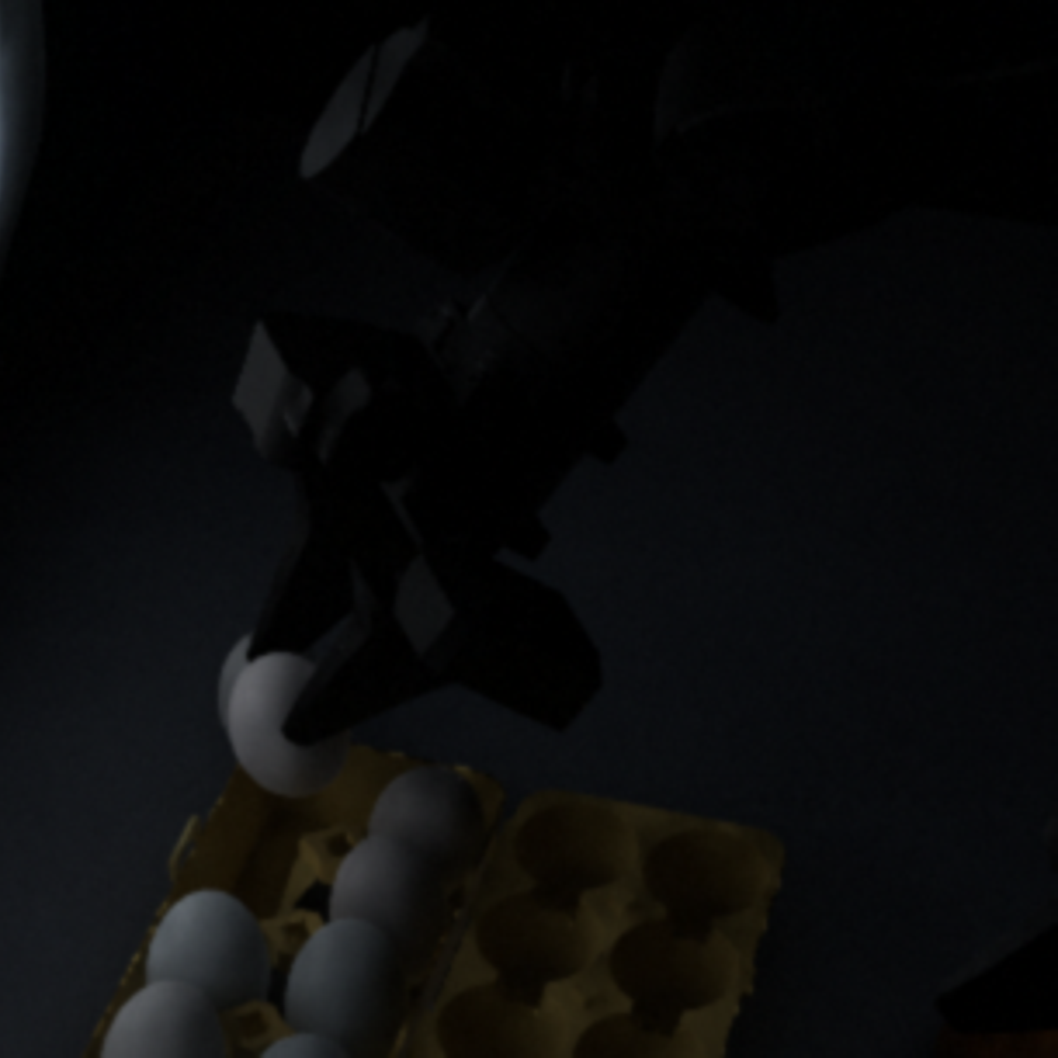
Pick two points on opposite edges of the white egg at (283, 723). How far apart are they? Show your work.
Real size ~ 5.0 cm
Opposite edges: (251, 662), (318, 790)
Size in pixels = sqrt((318 - 251)**2 + (790 - 662)**2) = 144 px
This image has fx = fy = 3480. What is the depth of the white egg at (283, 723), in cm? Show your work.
Depth = focal length * real size / size in pixels = 3480 * 5.0 / 144 = 120.8 cm
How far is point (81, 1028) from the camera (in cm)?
115.0
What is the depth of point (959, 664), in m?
1.277
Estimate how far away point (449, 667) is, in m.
1.050
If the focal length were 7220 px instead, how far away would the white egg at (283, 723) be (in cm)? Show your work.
Depth = focal length * real size / size in pixels = 7220 * 5.0 / 144 = 250.7 cm
